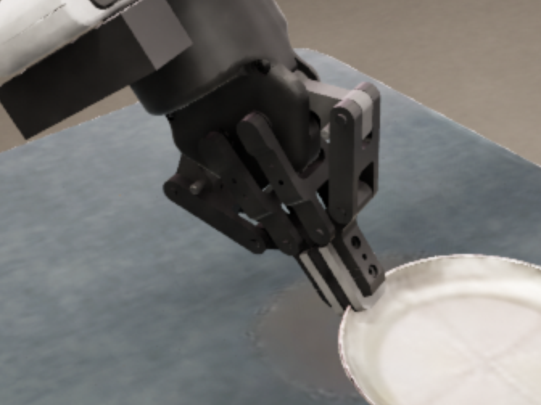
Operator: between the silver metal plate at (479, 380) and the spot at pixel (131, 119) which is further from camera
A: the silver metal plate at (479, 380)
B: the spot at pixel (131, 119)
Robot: B
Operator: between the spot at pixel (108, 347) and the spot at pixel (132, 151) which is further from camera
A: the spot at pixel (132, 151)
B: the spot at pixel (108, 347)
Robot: A
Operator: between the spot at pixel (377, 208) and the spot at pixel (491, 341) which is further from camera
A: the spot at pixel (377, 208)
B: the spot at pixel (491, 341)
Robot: A
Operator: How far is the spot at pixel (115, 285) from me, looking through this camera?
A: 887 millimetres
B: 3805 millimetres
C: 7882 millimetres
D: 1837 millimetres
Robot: A
